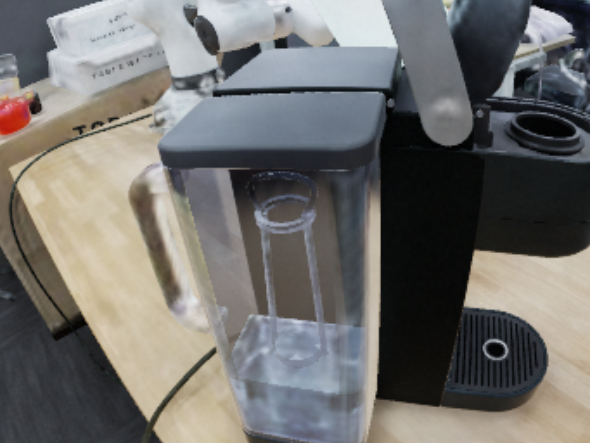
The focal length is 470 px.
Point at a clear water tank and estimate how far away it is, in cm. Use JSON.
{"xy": [281, 369], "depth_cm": 33.7}
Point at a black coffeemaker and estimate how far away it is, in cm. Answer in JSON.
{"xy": [435, 215], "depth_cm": 30.7}
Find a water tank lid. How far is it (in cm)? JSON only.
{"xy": [288, 134], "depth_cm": 23.3}
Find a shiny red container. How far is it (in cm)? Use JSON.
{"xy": [4, 115], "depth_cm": 116.0}
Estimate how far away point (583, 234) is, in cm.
28.4
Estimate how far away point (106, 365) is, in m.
1.499
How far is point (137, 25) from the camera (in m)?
1.355
